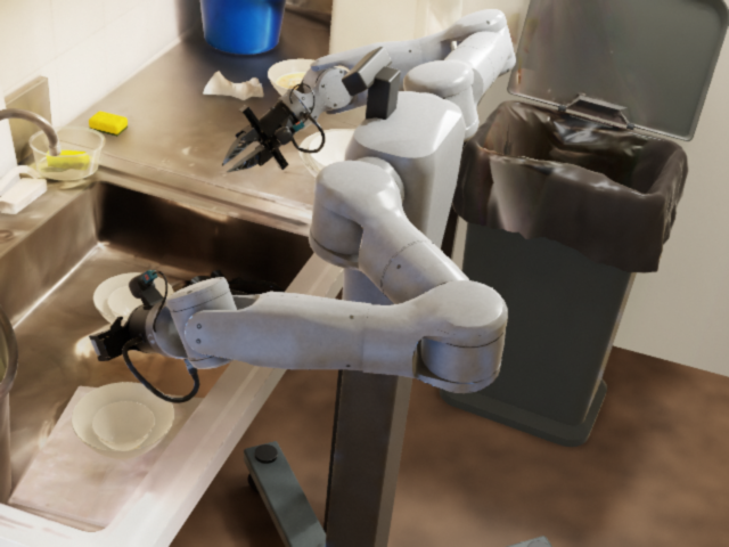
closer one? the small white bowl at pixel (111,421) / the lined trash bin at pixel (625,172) small white bowl
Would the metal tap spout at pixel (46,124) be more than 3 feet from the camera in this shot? Yes
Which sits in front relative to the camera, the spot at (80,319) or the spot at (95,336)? spot at (95,336)
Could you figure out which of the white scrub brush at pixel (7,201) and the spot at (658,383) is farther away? spot at (658,383)
